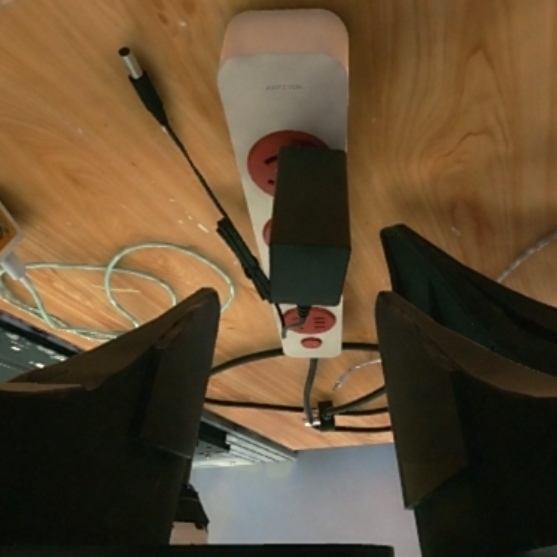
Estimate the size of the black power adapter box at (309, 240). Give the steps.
Real span: about 5.9 cm
Endpoints: (309, 147), (309, 309)
Apparent span = 309 - 147 = 162 px
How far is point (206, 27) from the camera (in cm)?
16.1
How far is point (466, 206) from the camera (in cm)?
24.0
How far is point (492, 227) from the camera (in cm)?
25.5
